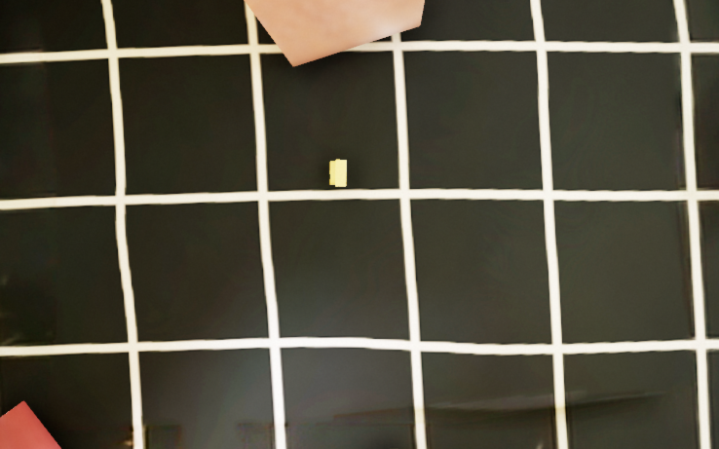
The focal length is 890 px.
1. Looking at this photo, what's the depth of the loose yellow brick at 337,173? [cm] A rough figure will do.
About 26 centimetres.
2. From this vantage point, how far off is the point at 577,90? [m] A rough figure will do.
About 0.26 metres.
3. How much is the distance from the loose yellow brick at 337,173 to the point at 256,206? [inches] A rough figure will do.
About 1 inch.
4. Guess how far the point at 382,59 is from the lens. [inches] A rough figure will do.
About 10 inches.
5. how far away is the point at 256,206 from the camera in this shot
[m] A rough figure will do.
About 0.26 metres.
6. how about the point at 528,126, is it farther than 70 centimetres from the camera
No.
